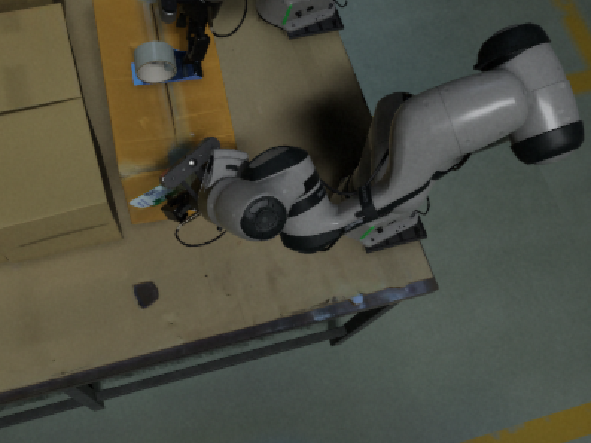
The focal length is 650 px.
Give an estimate of the distance between the tape dispenser near (151, 66) and the spot at (64, 424). Use feet. Just the number. -> 4.7
Give an estimate of the distance between the spot at (237, 164) and the spot at (124, 250). Use feet. Just the number. -> 1.9
Give an estimate of the distance between the spot at (301, 369) and the spot at (420, 364). Use feet. Just the number. -> 1.5
Give an estimate of the distance between the spot at (155, 201) and the spot at (252, 179). Use feet. Just the number. -> 1.7
